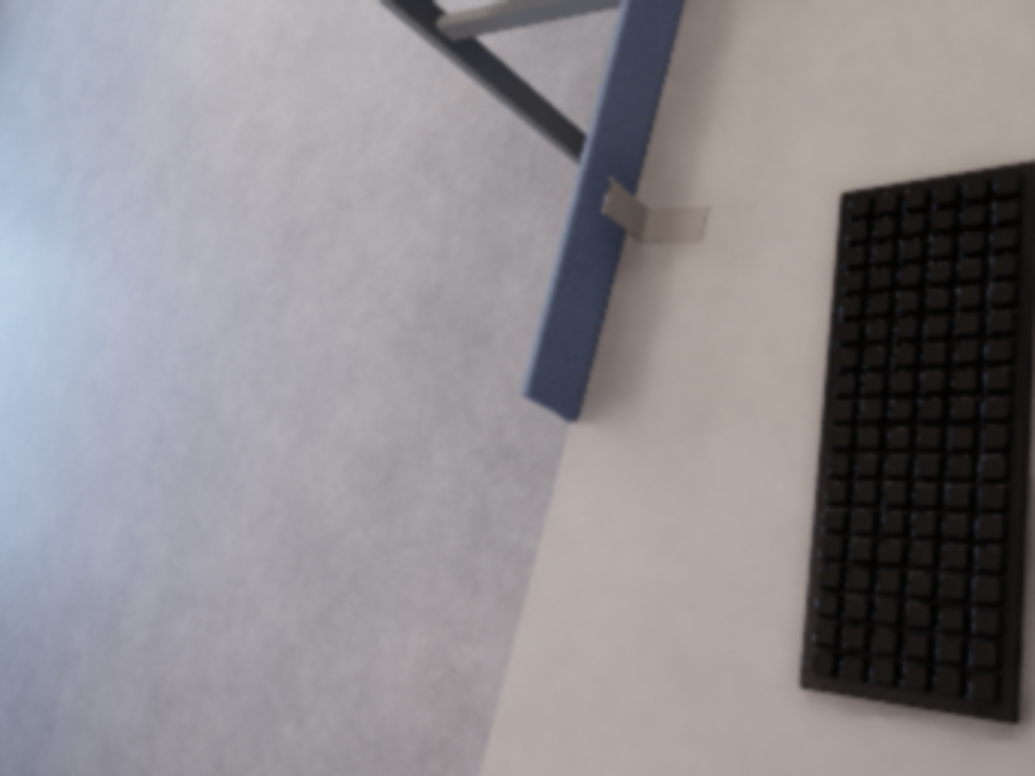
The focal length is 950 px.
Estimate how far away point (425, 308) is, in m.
2.05
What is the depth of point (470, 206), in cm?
203.9
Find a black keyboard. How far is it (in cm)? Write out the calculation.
Pixel: (937, 557)
Edges: (910, 706), (932, 177)
Apparent size = sqrt((932 - 910)**2 + (706 - 177)**2) = 529 px
Physical size ~ 35.7 cm
Depth = focal length * physical size / apparent size = 950 * 35.7 / 529 = 64.1 cm
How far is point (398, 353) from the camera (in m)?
2.07
